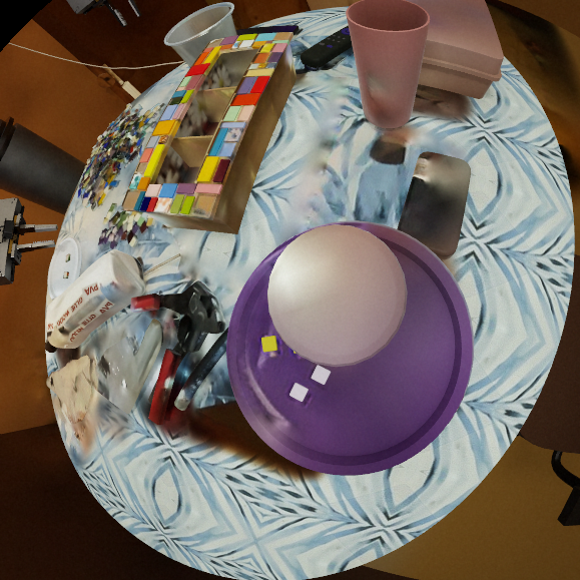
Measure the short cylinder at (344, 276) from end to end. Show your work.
Physical size ≈ 8.1 cm
Edge pixels: (310, 361), (363, 230)
Size in pixels = √((363 - 310)² + (361 - 230)²) = 141 px
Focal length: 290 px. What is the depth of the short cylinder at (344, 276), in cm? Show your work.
Distance = focal length · physical size / size in pixels = 290 · 8.1 / 141 = 16.7 cm
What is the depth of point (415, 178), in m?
0.266
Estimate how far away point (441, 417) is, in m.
0.195
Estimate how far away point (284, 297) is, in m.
0.165
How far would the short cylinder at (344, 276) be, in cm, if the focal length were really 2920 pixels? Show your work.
Distance = focal length · physical size / size in pixels = 2920 · 8.1 / 141 = 167.7 cm
